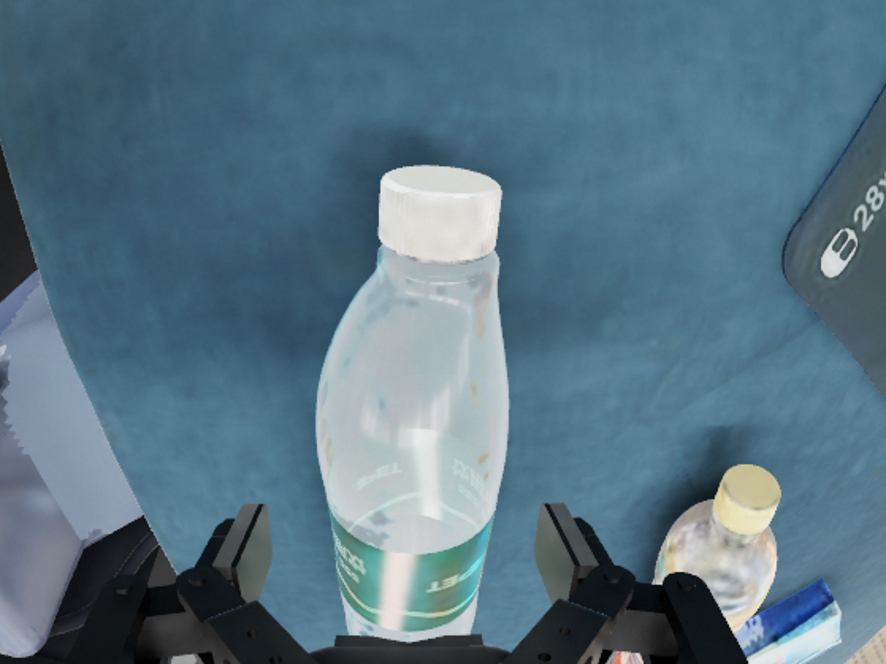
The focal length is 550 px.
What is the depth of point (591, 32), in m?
0.129
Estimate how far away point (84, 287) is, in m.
0.181
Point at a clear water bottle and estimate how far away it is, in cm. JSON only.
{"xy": [408, 499], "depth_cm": 15.5}
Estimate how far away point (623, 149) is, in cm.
15.1
